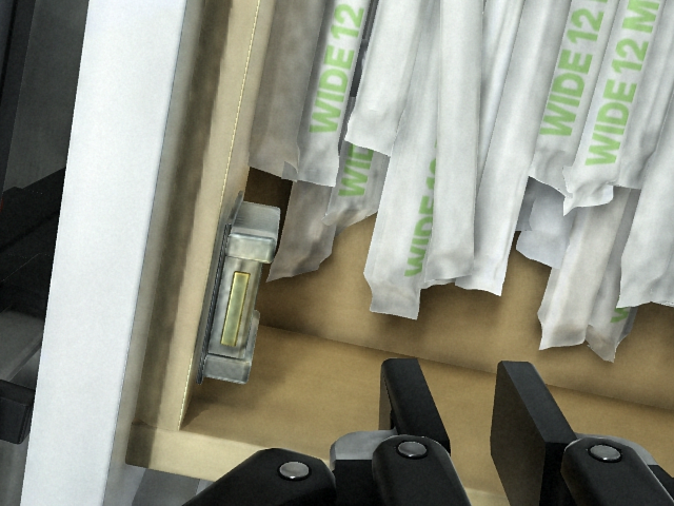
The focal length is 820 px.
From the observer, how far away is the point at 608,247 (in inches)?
10.57

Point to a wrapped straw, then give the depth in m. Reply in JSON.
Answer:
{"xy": [450, 214], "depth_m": 0.232}

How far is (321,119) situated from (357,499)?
5.39 inches

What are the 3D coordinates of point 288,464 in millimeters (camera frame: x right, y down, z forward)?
(-7, 30, 117)

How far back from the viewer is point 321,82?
0.232 m

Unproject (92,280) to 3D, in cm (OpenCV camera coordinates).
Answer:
(-5.1, 0.6, 17.0)

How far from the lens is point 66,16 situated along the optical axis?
93.5 centimetres

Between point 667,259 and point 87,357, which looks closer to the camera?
point 87,357

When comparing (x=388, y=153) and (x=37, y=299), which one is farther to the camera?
(x=37, y=299)

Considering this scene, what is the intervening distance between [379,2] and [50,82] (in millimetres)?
814

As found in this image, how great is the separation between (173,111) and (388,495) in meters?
0.093

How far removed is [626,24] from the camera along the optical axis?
0.231 meters

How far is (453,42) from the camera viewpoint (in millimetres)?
220

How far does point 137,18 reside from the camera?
15.6 cm

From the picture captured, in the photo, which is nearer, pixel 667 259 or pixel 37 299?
pixel 667 259

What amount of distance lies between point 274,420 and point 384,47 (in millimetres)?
107

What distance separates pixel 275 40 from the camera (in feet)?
0.759

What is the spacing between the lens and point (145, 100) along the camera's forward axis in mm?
160
